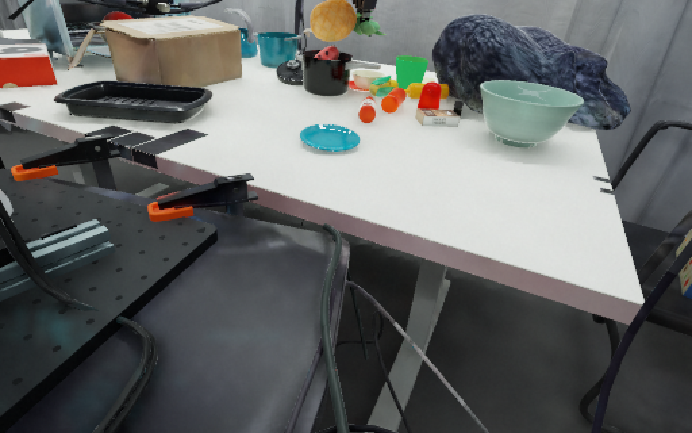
<question>Camera distance of the black tray @ (169, 104)?</question>
<answer>29.3 inches</answer>
<question>Measure how far the round golden-tan toy @ (338, 26) and the brown cardboard box @ (153, 60) are from each other.</question>
<answer>15.0 inches</answer>
<question>Please report the distance between the lens and the black pot @ (334, 71).</question>
<answer>33.0 inches</answer>
<question>Camera-to-round golden-tan toy @ (338, 26) range?</question>
<answer>31.3 inches</answer>
<question>distance from camera to the point at (139, 412)?</question>
<answer>9.1 inches</answer>
<question>Work out how far the point at (445, 4) is from the camera's viewpoint.</question>
<answer>52.1 inches</answer>
<question>How far away from the viewer does the brown cardboard box @ (153, 60) sit?</question>
<answer>30.3 inches</answer>
<question>How much distance separates the camera from the point at (206, 126)?</question>
<answer>26.2 inches</answer>
